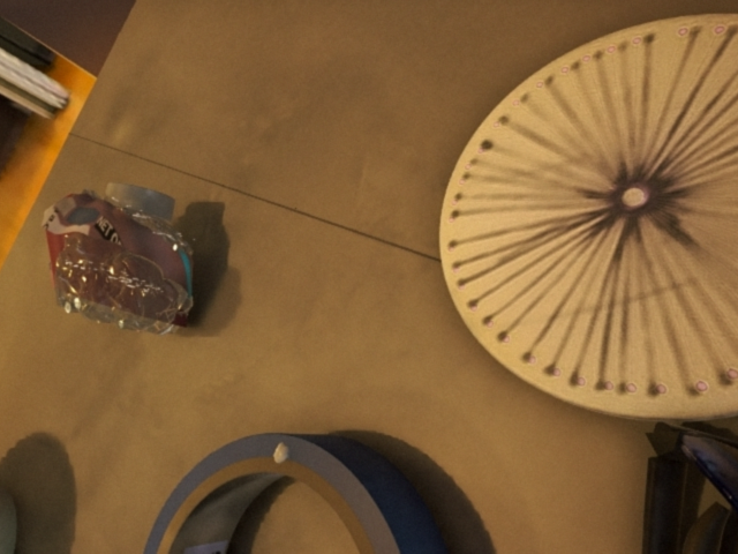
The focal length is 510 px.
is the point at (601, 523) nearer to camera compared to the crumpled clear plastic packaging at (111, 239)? yep
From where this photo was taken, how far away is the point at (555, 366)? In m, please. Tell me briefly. Depth: 0.125 m.
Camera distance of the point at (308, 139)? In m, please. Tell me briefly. Roughly 0.210 m from the viewpoint.
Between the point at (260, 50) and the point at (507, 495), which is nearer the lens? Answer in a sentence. The point at (507, 495) is in front.
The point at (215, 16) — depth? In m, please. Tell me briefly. Around 0.284 m.
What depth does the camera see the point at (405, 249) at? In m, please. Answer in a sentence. The depth is 0.168 m.
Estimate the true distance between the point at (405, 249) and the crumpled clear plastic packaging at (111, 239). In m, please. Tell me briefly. Just about 0.111 m.
